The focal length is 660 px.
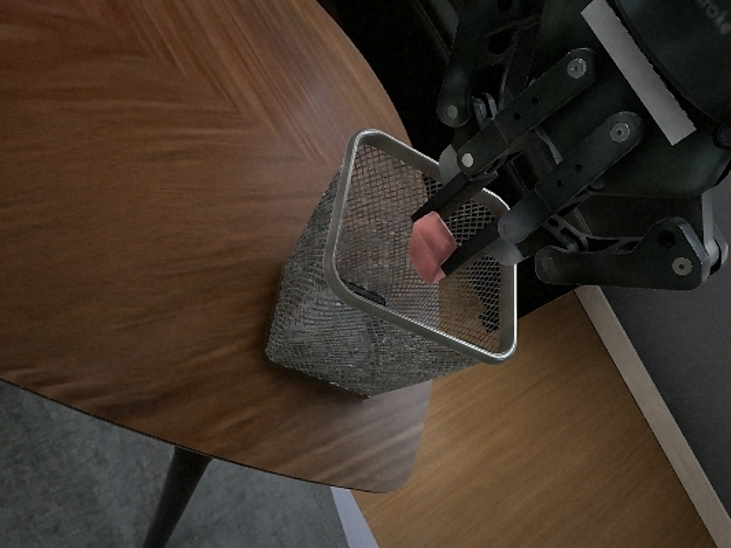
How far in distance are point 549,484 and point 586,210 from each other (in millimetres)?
738

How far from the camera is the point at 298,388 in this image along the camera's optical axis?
1.162 feet

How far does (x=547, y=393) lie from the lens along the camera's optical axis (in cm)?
185.2

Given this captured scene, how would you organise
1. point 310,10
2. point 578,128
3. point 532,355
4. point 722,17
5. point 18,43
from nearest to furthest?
point 722,17, point 578,128, point 18,43, point 310,10, point 532,355

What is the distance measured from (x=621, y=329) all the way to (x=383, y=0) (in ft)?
3.900

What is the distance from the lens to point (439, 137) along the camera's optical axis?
68.59 inches

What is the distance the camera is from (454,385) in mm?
1693

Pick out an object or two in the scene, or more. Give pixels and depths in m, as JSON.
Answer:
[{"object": "pink eraser", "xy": [428, 254], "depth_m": 0.283}, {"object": "mesh container", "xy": [347, 344], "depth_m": 0.305}]

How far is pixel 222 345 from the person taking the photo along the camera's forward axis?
0.343m

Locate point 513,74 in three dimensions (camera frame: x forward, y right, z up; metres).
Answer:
(1.583, 0.360, 0.485)

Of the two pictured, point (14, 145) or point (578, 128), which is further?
point (14, 145)

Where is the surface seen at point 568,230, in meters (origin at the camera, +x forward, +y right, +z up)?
(0.248, 0.078, 0.017)

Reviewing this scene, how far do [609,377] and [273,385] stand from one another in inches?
73.65

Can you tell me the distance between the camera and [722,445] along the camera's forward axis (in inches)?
73.01

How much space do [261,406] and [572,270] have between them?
0.180m

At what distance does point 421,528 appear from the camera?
1483 mm

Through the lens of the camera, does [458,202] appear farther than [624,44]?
Yes

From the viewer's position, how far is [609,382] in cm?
200.5
